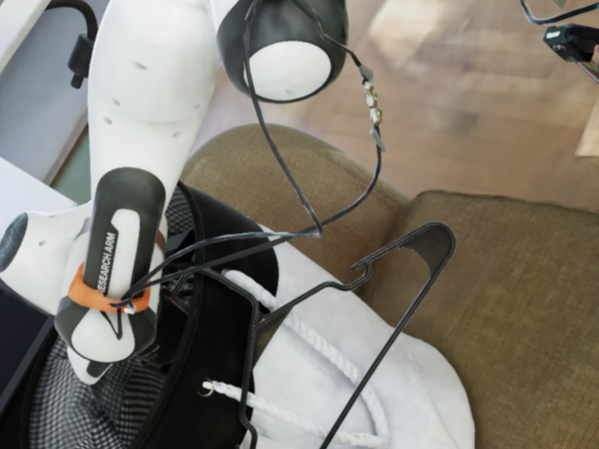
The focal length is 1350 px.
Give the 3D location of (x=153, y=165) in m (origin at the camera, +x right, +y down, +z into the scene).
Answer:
(-0.128, -0.052, 1.179)

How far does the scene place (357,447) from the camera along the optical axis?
4.960 ft

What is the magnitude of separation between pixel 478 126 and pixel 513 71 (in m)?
0.133

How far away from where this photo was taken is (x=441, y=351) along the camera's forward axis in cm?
176.1

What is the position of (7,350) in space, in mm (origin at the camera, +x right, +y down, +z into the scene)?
(-425, 184, 1947)

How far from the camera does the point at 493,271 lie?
1.746 meters

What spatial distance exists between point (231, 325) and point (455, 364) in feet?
1.387

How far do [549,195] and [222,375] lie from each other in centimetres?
124.1

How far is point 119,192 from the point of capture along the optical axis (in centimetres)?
117.8

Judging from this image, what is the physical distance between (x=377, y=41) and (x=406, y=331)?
146.4 cm

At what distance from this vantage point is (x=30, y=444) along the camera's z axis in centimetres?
153.3

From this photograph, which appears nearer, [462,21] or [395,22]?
[462,21]

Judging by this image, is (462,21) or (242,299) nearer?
(242,299)

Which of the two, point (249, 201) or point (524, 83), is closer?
point (249, 201)

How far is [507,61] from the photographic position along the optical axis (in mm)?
2774

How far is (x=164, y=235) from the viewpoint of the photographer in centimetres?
138.0

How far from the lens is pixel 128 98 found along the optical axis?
3.712 feet

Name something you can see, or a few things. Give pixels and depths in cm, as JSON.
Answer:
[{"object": "black clothes hanger", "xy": [435, 251], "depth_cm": 145.4}]
